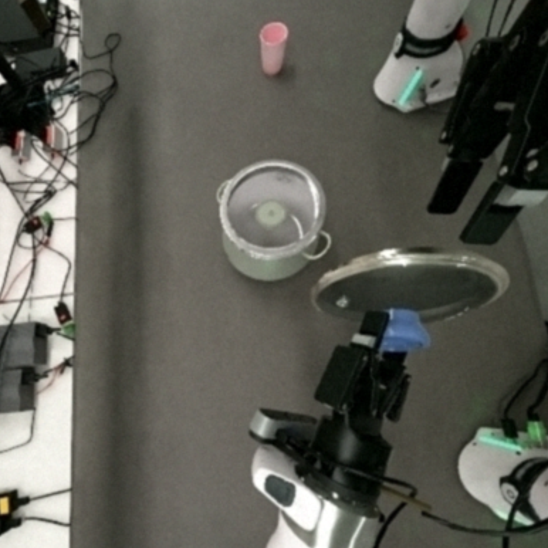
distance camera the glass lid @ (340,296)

About 29.1 cm from the camera.

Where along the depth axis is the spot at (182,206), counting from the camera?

Its depth is about 81.9 cm.

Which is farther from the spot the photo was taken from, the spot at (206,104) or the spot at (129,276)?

The spot at (206,104).

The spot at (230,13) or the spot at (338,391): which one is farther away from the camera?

My answer is the spot at (230,13).

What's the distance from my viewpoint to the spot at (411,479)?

58.2 cm from the camera.

